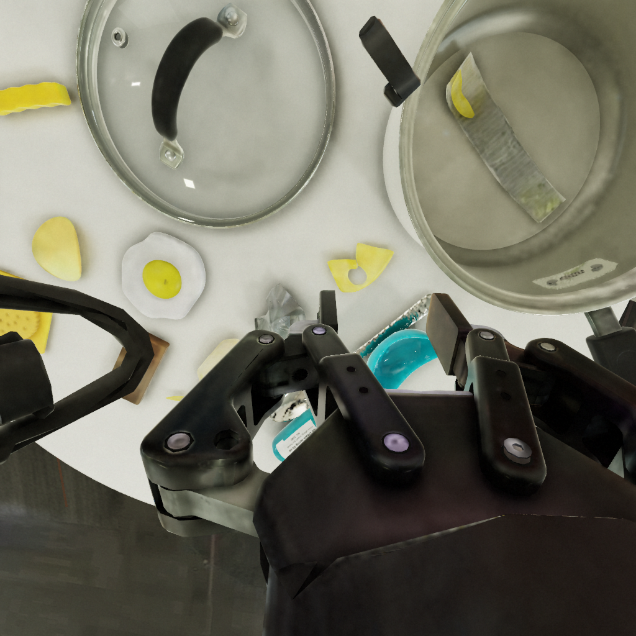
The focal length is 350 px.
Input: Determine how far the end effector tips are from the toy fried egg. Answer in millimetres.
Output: 192 millimeters
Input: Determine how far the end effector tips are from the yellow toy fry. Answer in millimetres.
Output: 259 millimeters
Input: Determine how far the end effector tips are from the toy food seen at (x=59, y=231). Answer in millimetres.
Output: 255 millimeters
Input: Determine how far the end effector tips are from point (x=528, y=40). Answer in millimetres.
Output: 209 millimeters
